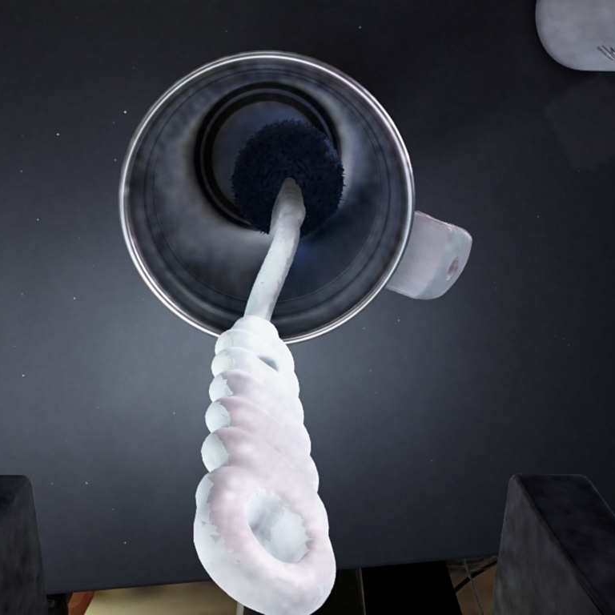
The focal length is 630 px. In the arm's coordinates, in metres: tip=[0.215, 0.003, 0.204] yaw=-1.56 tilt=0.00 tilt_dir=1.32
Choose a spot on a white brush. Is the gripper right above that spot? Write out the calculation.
White brush: pixel (248, 468)
Spot straight below the gripper: (269, 278)
Error right in the picture ≈ -0.003 m
Error up in the picture ≈ -0.008 m
Picture right, in the arm's axes = (cos(yaw), sin(yaw)) = (cos(-1.56), sin(-1.56)) = (0.011, -1.000)
Picture up, in the arm's axes = (-sin(yaw), cos(yaw)) = (1.000, 0.011)
Move = error right · picture right + error up · picture up = -0.003 · (0.011, -1.000) + (-0.008) · (1.000, 0.011) = (-0.008, 0.003) m
Goal = tip + move = (0.215, 0.003) + (-0.008, 0.003) = (0.207, 0.006) m
Distance to move = √((-0.008)² + 0.003²) = 0.009 m
Lined up (within 0.02 m)? 0.009 < 0.02, so yes
